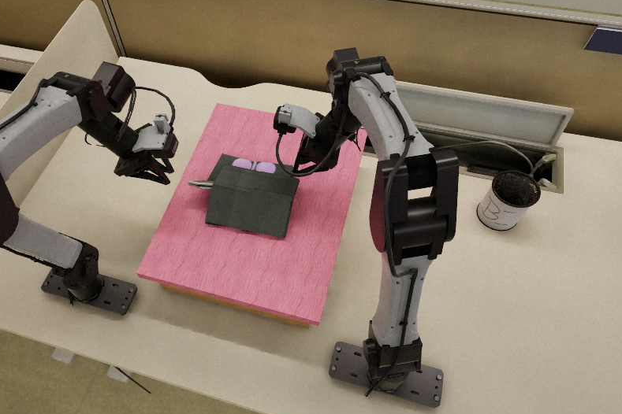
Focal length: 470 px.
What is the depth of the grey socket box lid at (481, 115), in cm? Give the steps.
Physical size ≈ 10.4 cm
Edge pixels: (478, 135), (485, 94)
Apparent size = √((485 - 478)² + (135 - 94)²) = 42 px
Depth = focal length × physical size / apparent size = 470 × 10.4 / 42 = 116.4 cm
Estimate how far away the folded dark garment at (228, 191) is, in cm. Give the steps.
Physical size ≈ 21.3 cm
Edge pixels: (186, 183), (292, 203)
Apparent size = √((292 - 186)² + (203 - 183)²) = 108 px
Depth = focal length × physical size / apparent size = 470 × 21.3 / 108 = 92.7 cm
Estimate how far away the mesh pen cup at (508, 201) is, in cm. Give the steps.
Physical size ≈ 9.3 cm
Edge pixels: (491, 185), (523, 215)
Apparent size = √((523 - 491)² + (215 - 185)²) = 44 px
Depth = focal length × physical size / apparent size = 470 × 9.3 / 44 = 99.3 cm
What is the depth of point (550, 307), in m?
0.923
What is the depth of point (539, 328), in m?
0.904
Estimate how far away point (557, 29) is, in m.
0.975
